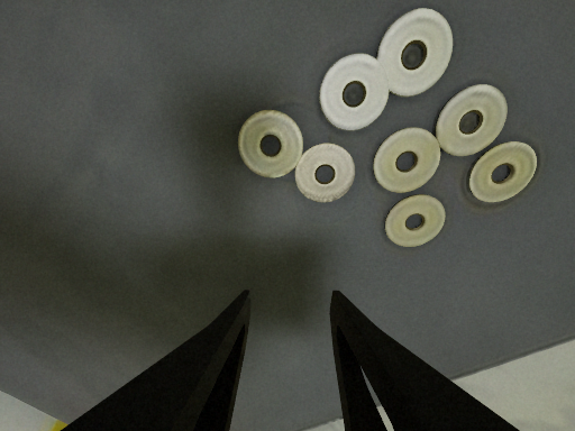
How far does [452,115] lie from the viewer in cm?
10.5

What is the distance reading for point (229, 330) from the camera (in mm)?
73

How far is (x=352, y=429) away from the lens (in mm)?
74

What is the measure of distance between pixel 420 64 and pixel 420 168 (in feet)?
0.150

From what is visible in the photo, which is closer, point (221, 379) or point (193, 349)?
point (193, 349)

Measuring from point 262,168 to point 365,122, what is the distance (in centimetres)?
5.4

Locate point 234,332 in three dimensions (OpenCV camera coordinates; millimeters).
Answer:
(-18, 40, 78)

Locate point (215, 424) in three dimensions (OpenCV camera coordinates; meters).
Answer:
(-0.024, 0.070, 0.076)

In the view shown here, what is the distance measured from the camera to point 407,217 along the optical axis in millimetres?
126

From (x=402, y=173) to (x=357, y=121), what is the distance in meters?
0.035

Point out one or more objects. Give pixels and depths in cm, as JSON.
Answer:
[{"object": "washer", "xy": [304, 166], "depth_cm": 11.6}]

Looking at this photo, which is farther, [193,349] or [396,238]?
[396,238]

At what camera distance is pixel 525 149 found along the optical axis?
110 millimetres

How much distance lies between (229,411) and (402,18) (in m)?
0.162

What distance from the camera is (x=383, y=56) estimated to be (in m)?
0.096

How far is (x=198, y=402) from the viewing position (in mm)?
51

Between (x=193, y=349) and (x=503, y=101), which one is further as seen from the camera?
(x=503, y=101)

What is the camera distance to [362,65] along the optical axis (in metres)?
0.098
